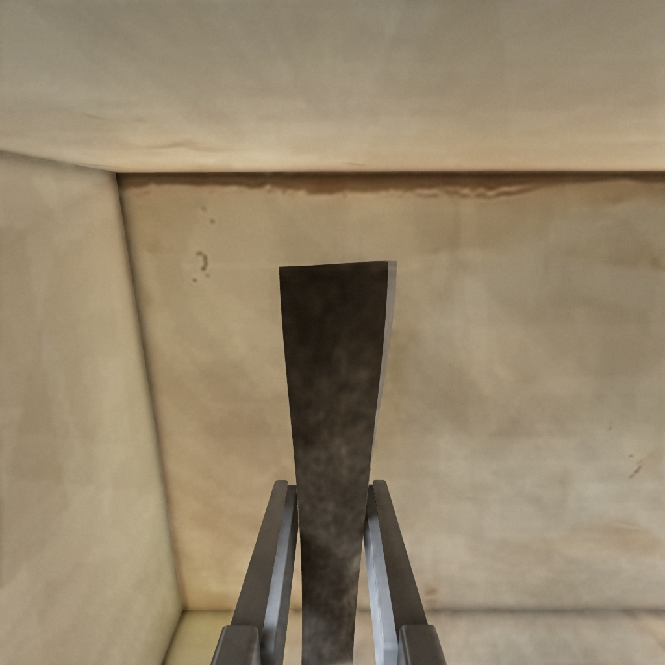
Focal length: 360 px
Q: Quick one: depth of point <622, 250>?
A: 8.3 inches
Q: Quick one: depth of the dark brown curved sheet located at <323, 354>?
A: 3.4 inches
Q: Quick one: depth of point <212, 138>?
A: 4.4 inches
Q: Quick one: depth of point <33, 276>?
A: 5.7 inches
